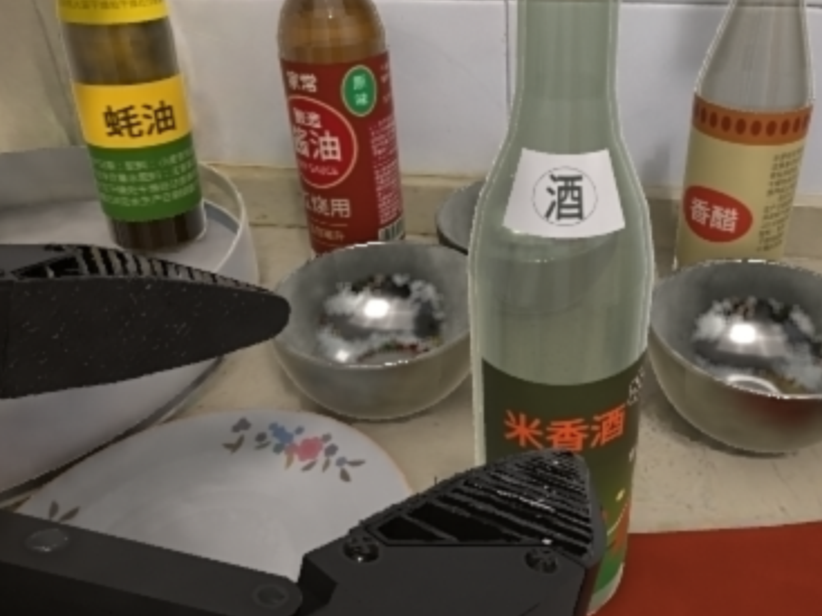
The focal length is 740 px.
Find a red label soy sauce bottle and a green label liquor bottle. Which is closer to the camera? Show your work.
Red label soy sauce bottle: pixel (337, 52), depth ≈ 39.0 cm
Green label liquor bottle: pixel (581, 189), depth ≈ 19.0 cm
Depths: 19.0 < 39.0
Closer: green label liquor bottle
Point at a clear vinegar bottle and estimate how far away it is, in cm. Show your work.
Pixel: (771, 61)
Opposite edges: (703, 64), (812, 78)
Apparent size = √((812 − 703)² + (78 − 64)²) = 110 px
Physical size ≈ 5.5 cm
Distance from the camera = focal length × physical size ÷ apparent size = 740 × 5.5 ÷ 110 = 37.0 cm
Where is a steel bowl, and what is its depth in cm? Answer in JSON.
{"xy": [814, 352], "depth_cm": 38.3}
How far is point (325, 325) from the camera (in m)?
0.40
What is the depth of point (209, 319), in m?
0.19
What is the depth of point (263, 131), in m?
0.53
